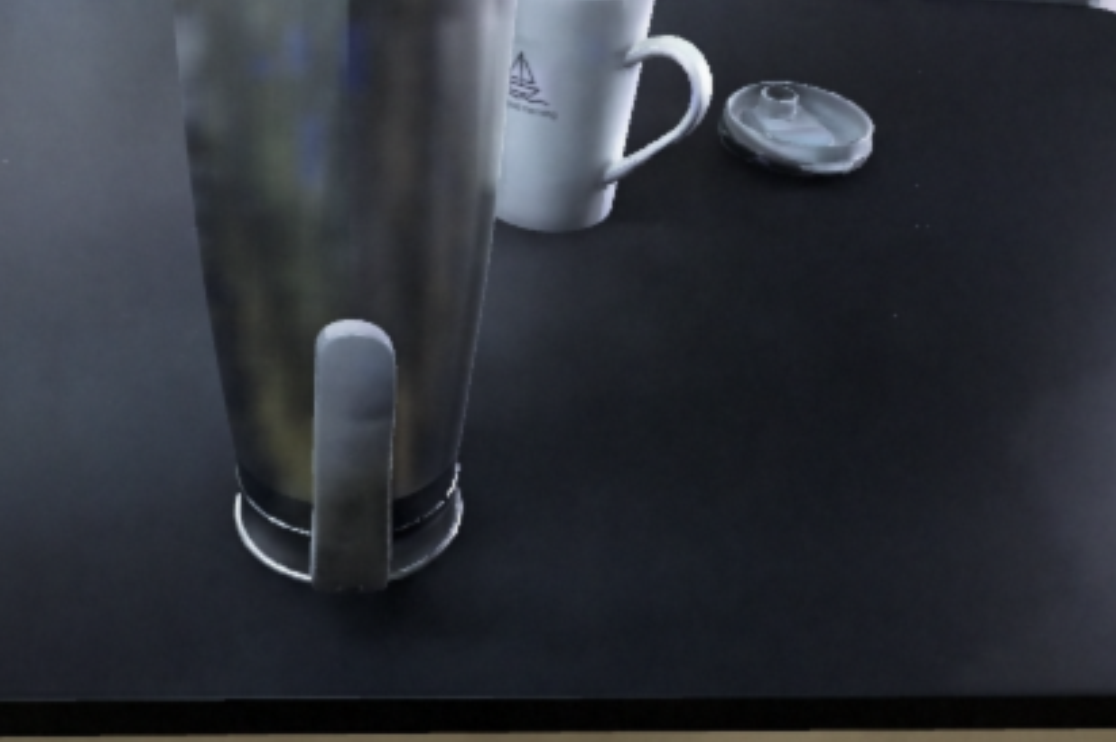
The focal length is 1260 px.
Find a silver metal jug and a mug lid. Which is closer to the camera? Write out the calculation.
Silver metal jug: at (302, 101), depth ~ 31.8 cm
Mug lid: at (816, 115), depth ~ 77.2 cm
Comparison: 31.8 < 77.2
Closer: silver metal jug
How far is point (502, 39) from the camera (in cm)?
34.1
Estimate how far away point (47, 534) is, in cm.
44.2
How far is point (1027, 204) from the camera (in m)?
0.715
